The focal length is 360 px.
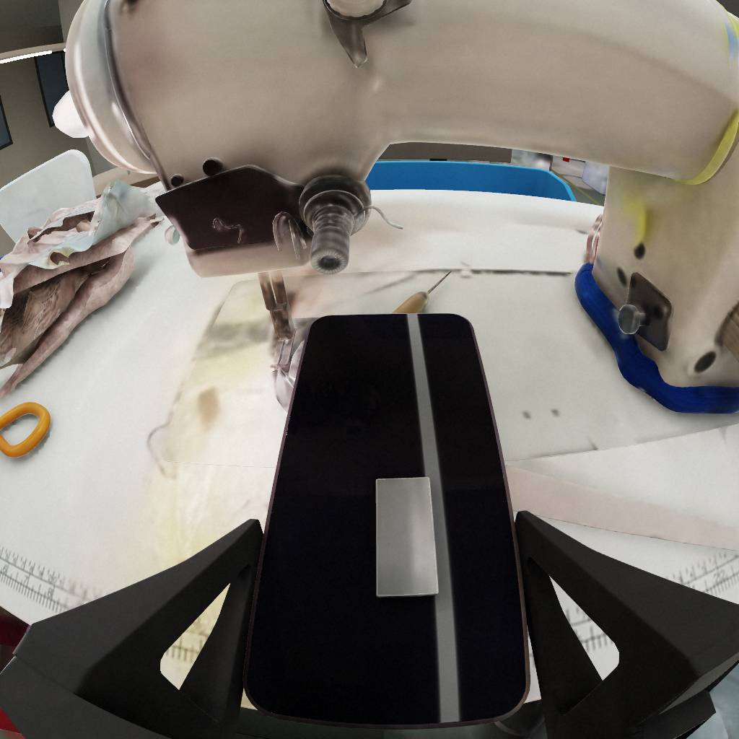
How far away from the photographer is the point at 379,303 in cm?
26.8

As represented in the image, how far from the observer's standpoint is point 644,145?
0.09 metres

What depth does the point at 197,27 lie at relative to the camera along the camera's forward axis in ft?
0.21

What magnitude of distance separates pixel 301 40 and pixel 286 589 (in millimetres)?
157

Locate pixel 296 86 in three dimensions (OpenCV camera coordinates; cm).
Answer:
(-2.3, -8.7, 8.7)

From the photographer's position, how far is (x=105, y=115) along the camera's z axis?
0.268ft

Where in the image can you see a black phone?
(414, 408)

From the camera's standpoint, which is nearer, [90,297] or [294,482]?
[294,482]

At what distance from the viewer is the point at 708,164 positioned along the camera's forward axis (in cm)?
8.8

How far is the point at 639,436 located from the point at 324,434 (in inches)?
7.18

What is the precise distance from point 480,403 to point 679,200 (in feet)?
0.51

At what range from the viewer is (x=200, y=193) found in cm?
11.7

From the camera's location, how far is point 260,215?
128 mm

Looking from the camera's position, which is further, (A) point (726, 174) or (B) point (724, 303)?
(B) point (724, 303)

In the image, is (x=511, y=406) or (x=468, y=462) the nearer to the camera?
(x=468, y=462)

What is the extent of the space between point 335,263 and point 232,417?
124 millimetres

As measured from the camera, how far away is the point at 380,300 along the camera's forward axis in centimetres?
27.0

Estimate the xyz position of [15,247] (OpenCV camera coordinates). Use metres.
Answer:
(-0.390, -0.135, 0.248)

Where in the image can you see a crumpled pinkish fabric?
(79, 250)
